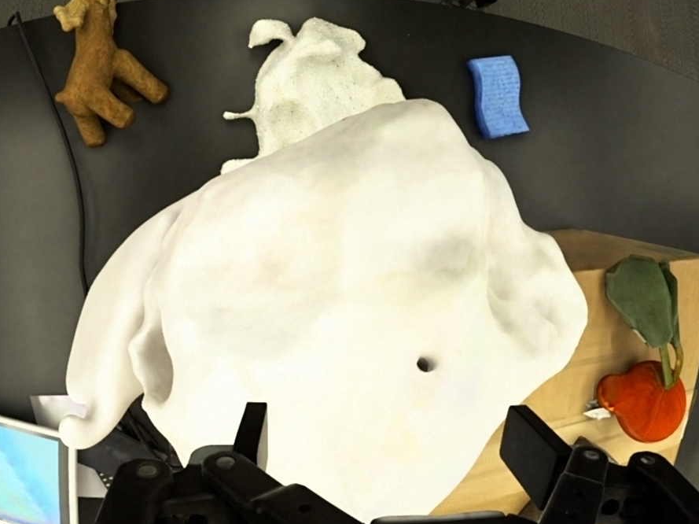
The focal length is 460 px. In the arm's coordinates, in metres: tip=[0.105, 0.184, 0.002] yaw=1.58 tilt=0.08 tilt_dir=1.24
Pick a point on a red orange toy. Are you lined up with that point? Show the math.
Red orange toy: pixel (639, 404)
Spot straight below the gripper: (349, 342)
Offset right in the image: about 0.277 m
Offset up in the image: about -0.070 m
Image right, in the arm's axes = (cos(yaw), sin(yaw)) = (cos(1.58), sin(1.58)) = (-0.009, 1.000)
Image up, in the arm's axes = (-sin(yaw), cos(yaw)) = (-1.000, -0.009)
Move = offset right * image right + offset up * image up = 0.277 * (-0.009, 1.000) + (-0.070) * (-1.000, -0.009) = (0.068, 0.278) m
Goal = tip + move = (0.105, 0.184) + (0.068, 0.278) = (0.173, 0.462) m
Distance to move = sqrt(0.068^2 + 0.278^2) = 0.286 m
Lined up (within 0.02 m)? 0.286 >= 0.02, so no
